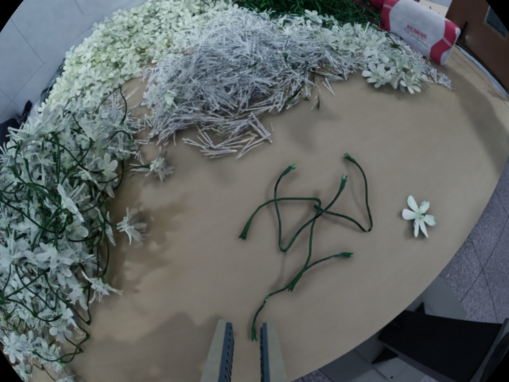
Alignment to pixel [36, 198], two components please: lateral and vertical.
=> Left 21.5 centimeters, then up 6.0 centimeters.
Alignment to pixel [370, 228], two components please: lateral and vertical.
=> Right 9.1 centimeters, then up 3.8 centimeters.
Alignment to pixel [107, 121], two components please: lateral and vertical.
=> Left 15.0 centimeters, then up 12.8 centimeters.
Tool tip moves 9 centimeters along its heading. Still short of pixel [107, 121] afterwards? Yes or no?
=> Yes.
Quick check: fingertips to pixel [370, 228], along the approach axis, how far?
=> 5.5 centimeters.
